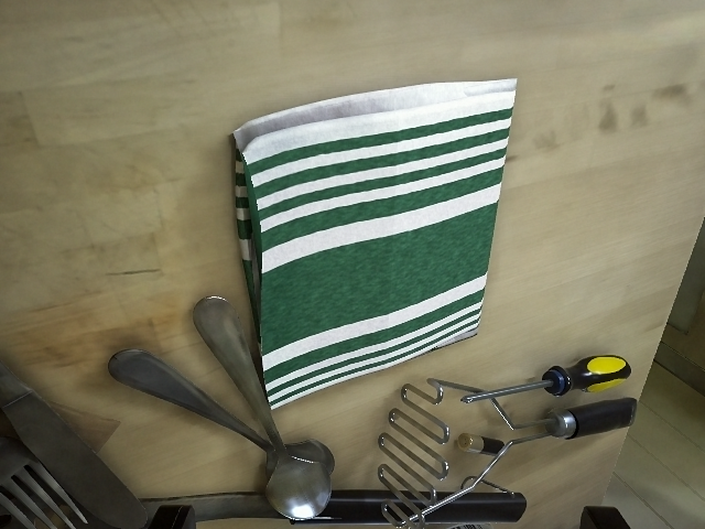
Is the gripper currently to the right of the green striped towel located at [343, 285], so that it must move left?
Yes
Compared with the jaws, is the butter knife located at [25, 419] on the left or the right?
Left
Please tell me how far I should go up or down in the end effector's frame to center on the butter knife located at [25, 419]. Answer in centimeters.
5 cm down
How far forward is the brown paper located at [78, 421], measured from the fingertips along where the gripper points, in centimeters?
About 14 cm
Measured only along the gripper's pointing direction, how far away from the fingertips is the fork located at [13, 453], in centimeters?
About 12 cm
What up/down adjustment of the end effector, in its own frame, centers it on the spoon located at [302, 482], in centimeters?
13 cm down
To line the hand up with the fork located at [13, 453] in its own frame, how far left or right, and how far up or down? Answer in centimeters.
18 cm to the left / 7 cm down
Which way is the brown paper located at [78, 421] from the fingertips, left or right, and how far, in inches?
6 in to the left
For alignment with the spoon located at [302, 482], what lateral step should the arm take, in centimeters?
4 cm to the left
